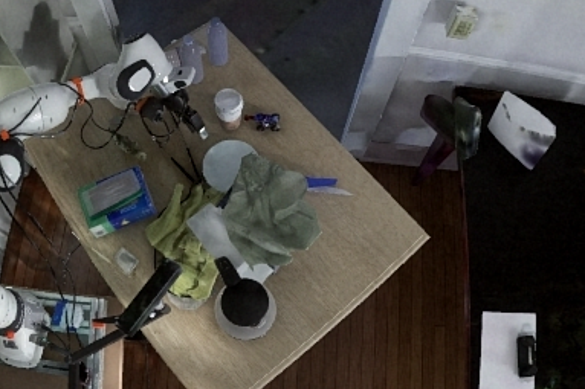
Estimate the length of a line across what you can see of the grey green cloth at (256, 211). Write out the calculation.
Physical span: about 19.3 cm
Endpoints: (224, 221), (303, 198)
Apparent span = sqrt((303 - 224)^2 + (221 - 198)^2) = 82 px
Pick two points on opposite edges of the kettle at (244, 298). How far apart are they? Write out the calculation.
Physical span: about 13.2 cm
Endpoints: (217, 298), (273, 298)
Apparent span = 273 - 217 = 56 px
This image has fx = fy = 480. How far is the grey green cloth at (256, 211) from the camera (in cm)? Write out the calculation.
Depth = focal length * physical span / apparent span = 480 * 19.3 / 82 = 113.0 cm
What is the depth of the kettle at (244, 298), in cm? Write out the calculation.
Depth = focal length * physical span / apparent span = 480 * 13.2 / 56 = 113.1 cm
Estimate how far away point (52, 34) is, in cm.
145.0
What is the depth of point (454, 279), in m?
2.224
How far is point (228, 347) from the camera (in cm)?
118.9
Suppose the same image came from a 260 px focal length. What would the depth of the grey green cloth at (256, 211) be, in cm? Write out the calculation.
Depth = focal length * physical span / apparent span = 260 * 19.3 / 82 = 61.2 cm
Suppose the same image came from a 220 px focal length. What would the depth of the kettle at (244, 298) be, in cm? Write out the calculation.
Depth = focal length * physical span / apparent span = 220 * 13.2 / 56 = 51.9 cm
